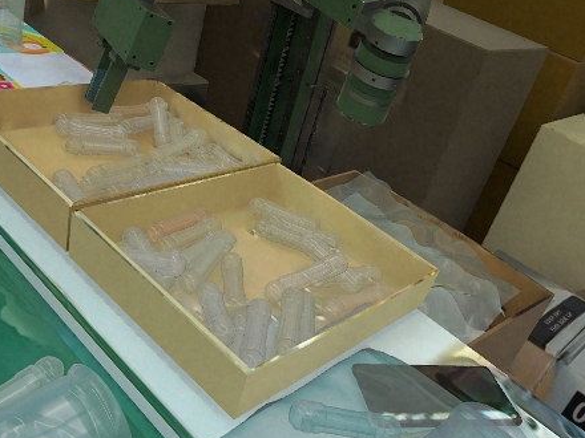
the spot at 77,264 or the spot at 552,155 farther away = spot at 552,155
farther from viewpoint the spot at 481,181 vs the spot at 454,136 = spot at 481,181
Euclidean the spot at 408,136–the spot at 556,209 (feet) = 1.7
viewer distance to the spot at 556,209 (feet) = 6.2
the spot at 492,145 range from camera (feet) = 6.7
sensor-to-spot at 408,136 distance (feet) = 6.1
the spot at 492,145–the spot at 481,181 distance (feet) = 0.5
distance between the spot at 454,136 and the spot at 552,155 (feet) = 1.1
